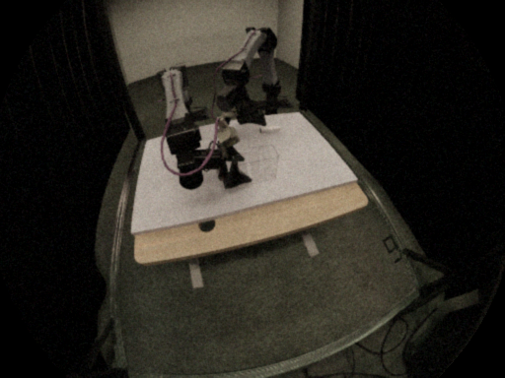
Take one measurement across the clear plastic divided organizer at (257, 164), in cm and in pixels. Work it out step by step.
Actual span ≈ 11.0 cm
Edge pixels: (253, 147), (261, 181)
Apparent span = √((261 - 253)² + (181 - 147)²) = 35 px
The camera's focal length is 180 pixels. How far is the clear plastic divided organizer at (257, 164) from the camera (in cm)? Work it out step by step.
Depth = focal length · actual span / apparent span = 180 · 11.0 / 35 = 56.6 cm
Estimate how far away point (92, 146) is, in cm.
112.8
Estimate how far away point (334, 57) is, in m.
1.288
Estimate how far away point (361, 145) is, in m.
1.414
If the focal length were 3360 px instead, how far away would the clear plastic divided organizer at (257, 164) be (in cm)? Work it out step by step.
Depth = focal length · actual span / apparent span = 3360 · 11.0 / 35 = 1056.0 cm
